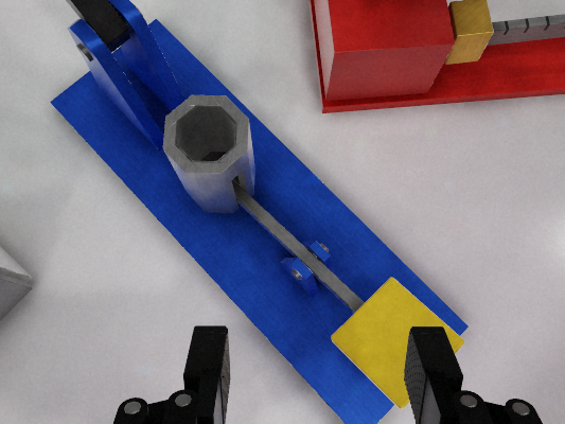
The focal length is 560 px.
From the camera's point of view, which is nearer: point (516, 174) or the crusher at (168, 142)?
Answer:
The crusher at (168, 142)
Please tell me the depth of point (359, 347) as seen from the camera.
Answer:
0.23 m
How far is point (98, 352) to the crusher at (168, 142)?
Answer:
0.12 m
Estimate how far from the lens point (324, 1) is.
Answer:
0.28 m
